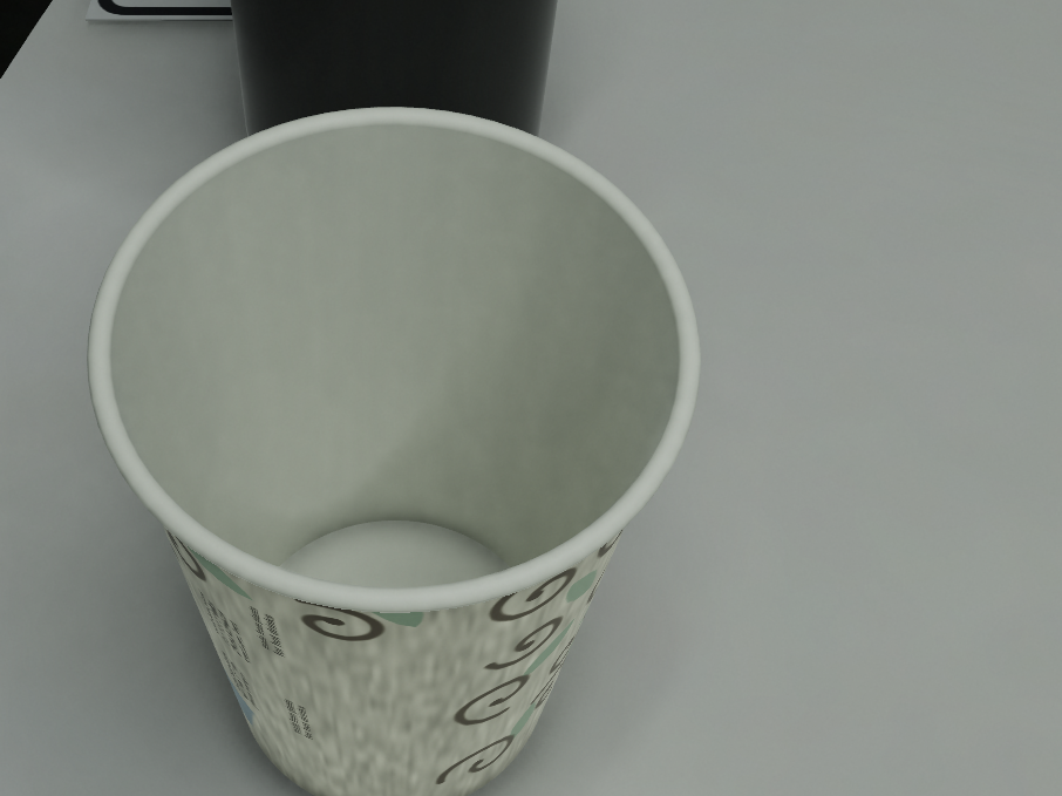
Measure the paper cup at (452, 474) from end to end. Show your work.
True size ≈ 10.3 cm
Edges: (275, 126), (556, 679)
Size in pixels = √((556 - 275)² + (679 - 126)²) = 620 px
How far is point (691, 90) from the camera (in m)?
0.50
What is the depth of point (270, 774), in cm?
39.4
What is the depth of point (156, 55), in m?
0.49
